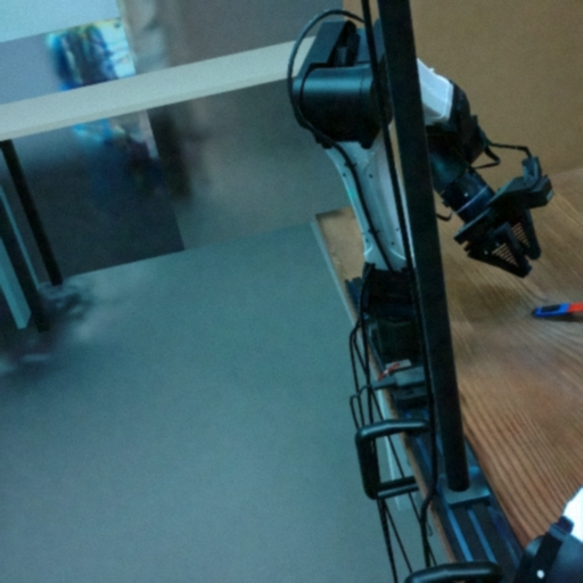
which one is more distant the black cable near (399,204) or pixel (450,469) Probably pixel (450,469).
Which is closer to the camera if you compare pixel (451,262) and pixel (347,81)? Pixel (347,81) is closest.
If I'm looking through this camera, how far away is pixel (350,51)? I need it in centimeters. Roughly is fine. Close to 82 cm.
